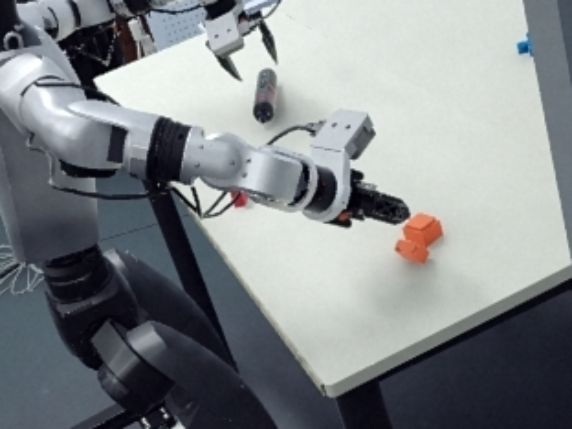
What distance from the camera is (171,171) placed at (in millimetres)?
1000

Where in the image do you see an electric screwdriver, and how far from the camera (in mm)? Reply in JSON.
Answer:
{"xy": [264, 77], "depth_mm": 1686}

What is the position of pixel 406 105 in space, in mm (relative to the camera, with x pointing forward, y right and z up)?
(1521, 175, 160)

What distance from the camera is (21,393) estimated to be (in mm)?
2556

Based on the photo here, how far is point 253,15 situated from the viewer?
1576 mm

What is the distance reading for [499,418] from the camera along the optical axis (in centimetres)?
203.7

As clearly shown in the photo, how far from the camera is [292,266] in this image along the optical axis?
48.21 inches

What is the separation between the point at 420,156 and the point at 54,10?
0.57 m

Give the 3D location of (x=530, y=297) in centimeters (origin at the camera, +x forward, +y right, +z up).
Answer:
(107.7, 25.0, -8.5)

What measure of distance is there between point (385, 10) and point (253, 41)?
0.836 feet

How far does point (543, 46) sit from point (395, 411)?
159.8cm

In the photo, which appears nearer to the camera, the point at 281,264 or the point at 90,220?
the point at 281,264

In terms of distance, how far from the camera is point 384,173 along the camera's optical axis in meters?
1.36

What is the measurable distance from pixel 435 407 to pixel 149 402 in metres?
0.90

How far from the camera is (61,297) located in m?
1.41

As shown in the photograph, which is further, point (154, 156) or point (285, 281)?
point (285, 281)

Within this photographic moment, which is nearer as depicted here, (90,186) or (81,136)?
(81,136)

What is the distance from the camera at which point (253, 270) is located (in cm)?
124.1
